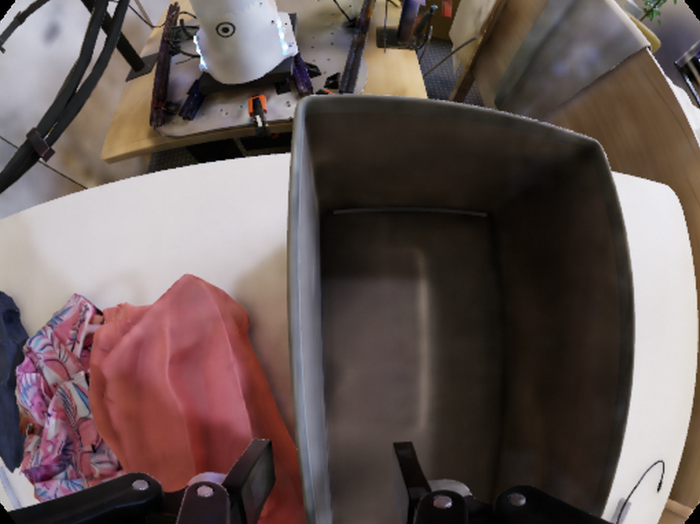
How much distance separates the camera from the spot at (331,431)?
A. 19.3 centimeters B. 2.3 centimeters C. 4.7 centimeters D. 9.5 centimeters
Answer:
A
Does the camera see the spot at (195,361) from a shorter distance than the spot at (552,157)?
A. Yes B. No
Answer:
B
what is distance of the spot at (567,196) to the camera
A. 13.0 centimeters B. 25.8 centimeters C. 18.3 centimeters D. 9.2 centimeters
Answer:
A
